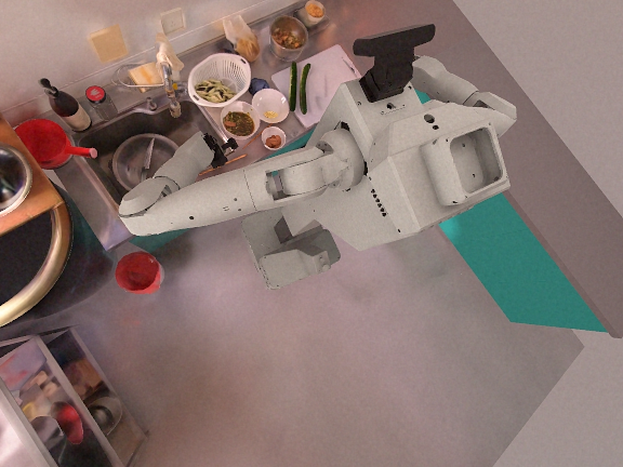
object width the white colander	1ft
distance from camera to the bag at (236, 28)	4ft
